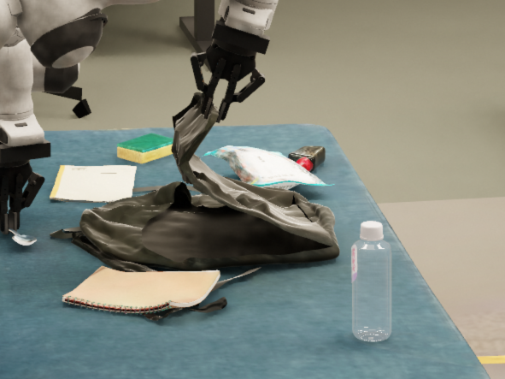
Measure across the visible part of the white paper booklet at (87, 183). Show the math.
Physical size ~ 14.3 cm
Opposite edges: (54, 183), (133, 183)
Size in pixels = 133 - 54 = 79 px
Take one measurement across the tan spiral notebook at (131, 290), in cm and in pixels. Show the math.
Physical size ~ 21.7 cm
Opposite edges: (75, 288), (208, 293)
Size in pixels = sqrt((208 - 75)**2 + (293 - 288)**2) = 133 px
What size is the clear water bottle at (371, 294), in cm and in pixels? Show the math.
Physical size ~ 15.4 cm
Opposite edges: (371, 241), (371, 341)
Size in pixels = 341 - 241 = 100 px
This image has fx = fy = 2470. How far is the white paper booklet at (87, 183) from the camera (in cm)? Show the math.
Distance from the camera = focal length * physical size / size in pixels = 2470 * 14.3 / 79 = 447.1 cm
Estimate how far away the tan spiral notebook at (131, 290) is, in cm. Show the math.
Distance from the camera = focal length * physical size / size in pixels = 2470 * 21.7 / 133 = 403.0 cm
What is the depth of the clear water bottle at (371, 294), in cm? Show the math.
Distance from the camera = focal length * physical size / size in pixels = 2470 * 15.4 / 100 = 380.4 cm
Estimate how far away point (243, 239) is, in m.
4.20
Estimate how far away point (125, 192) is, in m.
4.43
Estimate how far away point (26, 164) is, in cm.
419.0
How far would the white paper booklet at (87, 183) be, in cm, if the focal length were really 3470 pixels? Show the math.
Distance from the camera = focal length * physical size / size in pixels = 3470 * 14.3 / 79 = 628.1 cm
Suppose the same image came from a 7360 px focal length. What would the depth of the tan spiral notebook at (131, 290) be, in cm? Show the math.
Distance from the camera = focal length * physical size / size in pixels = 7360 * 21.7 / 133 = 1200.8 cm
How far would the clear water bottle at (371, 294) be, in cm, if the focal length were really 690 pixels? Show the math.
Distance from the camera = focal length * physical size / size in pixels = 690 * 15.4 / 100 = 106.3 cm
